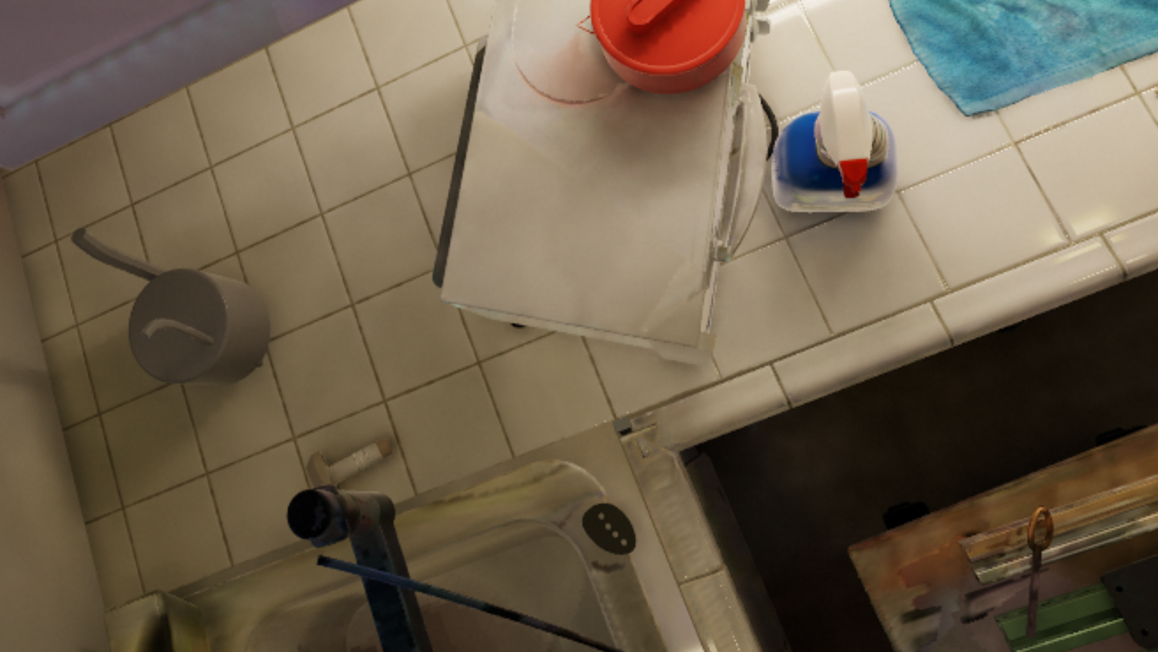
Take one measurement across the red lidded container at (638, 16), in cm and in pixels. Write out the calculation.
Physical size ≈ 12.2 cm
Edge pixels: (589, 3), (744, 3)
Apparent size = 744 − 589 = 155 px
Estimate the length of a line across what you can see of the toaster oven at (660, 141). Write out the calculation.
Physical size ≈ 26.0 cm
Edge pixels: (466, 103), (766, 162)
Apparent size = √((766 − 466)² + (162 − 103)²) = 306 px
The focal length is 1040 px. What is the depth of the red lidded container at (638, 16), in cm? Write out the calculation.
Depth = focal length × physical size ÷ apparent size = 1040 × 12.2 ÷ 155 = 81.9 cm
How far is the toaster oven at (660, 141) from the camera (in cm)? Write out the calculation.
Depth = focal length × physical size ÷ apparent size = 1040 × 26.0 ÷ 306 = 88.4 cm
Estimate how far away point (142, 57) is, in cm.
62.5
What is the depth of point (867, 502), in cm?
178.2
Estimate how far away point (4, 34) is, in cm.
55.5
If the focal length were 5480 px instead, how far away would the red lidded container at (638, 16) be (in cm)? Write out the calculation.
Depth = focal length × physical size ÷ apparent size = 5480 × 12.2 ÷ 155 = 431.3 cm
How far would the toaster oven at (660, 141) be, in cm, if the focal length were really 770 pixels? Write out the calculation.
Depth = focal length × physical size ÷ apparent size = 770 × 26.0 ÷ 306 = 65.4 cm
